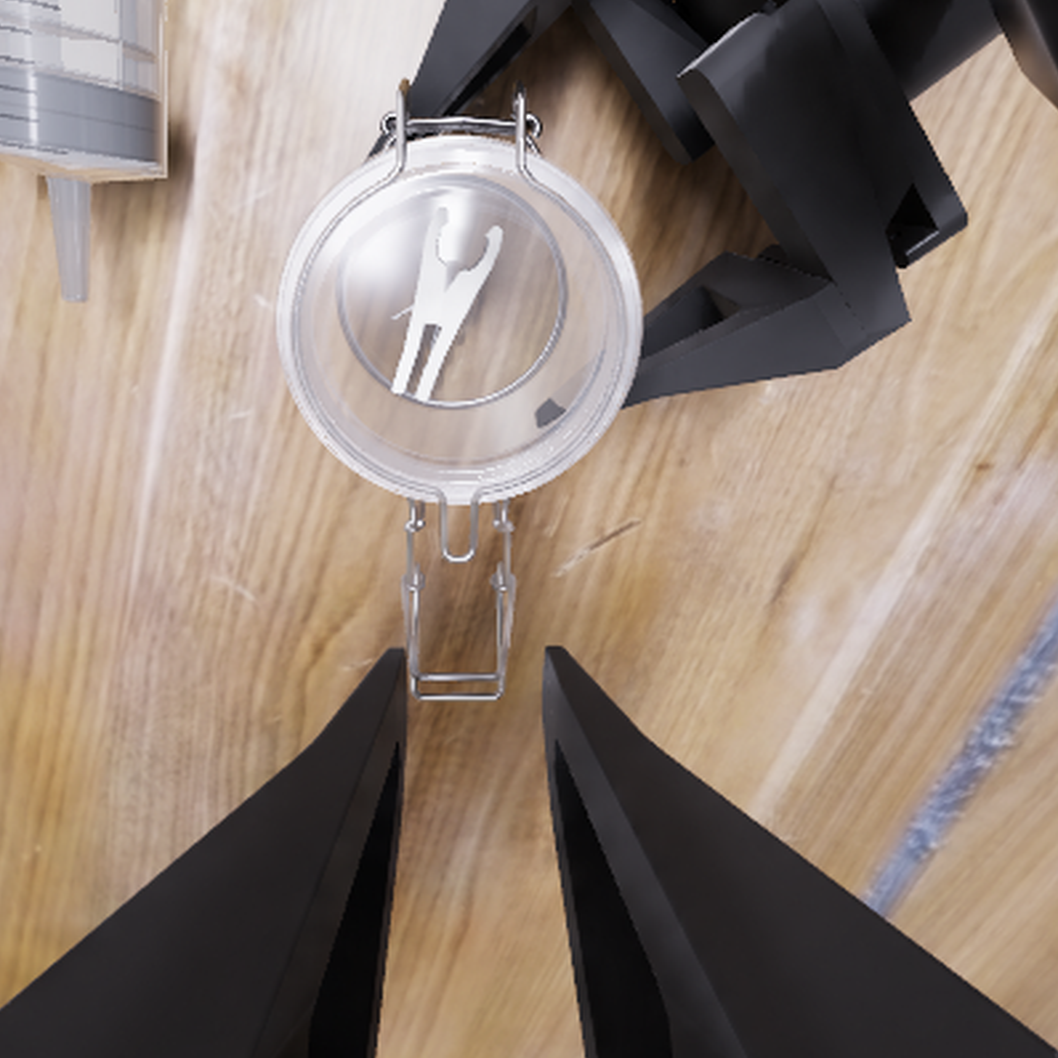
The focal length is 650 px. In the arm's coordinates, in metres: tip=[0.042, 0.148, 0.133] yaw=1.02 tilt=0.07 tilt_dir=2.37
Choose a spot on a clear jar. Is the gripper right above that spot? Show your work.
Clear jar: pixel (397, 304)
Going straight down, the gripper lands at: (469, 559)
Offset right in the image: about -0.014 m
Offset up in the image: about 0.059 m
Image right, in the arm's axes = (cos(yaw), sin(yaw)) = (cos(1.02), sin(1.02)) = (0.523, 0.852)
Image up, in the arm's axes = (-sin(yaw), cos(yaw)) = (-0.852, 0.523)
Move = offset right * image right + offset up * image up = -0.014 * (0.523, 0.852) + 0.059 * (-0.852, 0.523) = (-0.058, 0.019) m
Target = tip + move = (0.042, 0.148) + (-0.058, 0.019) = (-0.016, 0.167) m
Length of the move = sqrt((-0.058)^2 + 0.019^2) = 0.061 m
Lined up (within 0.02 m)? 0.061 >= 0.02, so no
